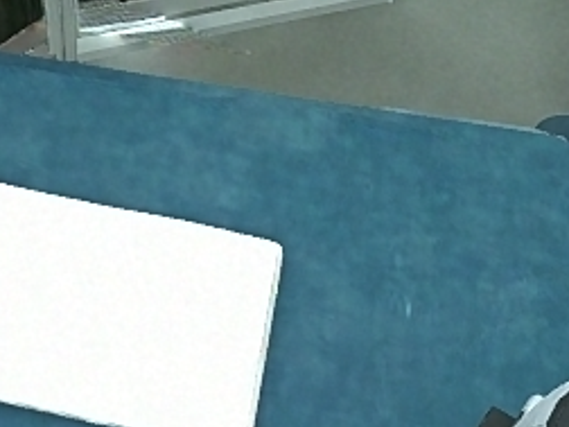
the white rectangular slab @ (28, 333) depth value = 34.0 in
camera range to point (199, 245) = 36.0 in
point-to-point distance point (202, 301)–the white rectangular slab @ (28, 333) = 4.7 in
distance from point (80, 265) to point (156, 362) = 3.5 in
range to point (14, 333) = 33.9 in
